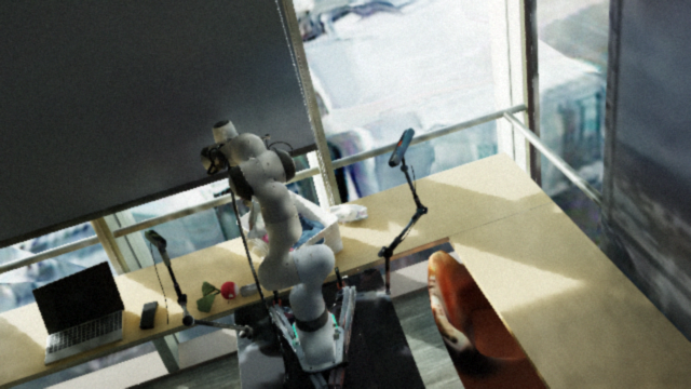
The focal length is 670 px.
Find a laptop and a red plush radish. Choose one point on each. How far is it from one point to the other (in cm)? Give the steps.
Laptop: pixel (68, 306), depth ≈ 278.5 cm
Red plush radish: pixel (231, 292), depth ≈ 271.2 cm
Gap in the image plane ≈ 69.3 cm
Depth gap = 278.5 - 271.2 = 7.3 cm
Total distance = sqrt(gap in the image plane^2 + depth gap^2) = sqrt(69.3^2 + 7.3^2) = 69.7 cm
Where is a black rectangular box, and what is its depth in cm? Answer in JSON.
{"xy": [150, 318], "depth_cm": 272.6}
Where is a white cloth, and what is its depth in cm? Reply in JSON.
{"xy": [360, 213], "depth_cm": 301.5}
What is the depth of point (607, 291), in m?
2.407
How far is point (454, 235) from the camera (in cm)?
281.7
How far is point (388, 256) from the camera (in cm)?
246.8
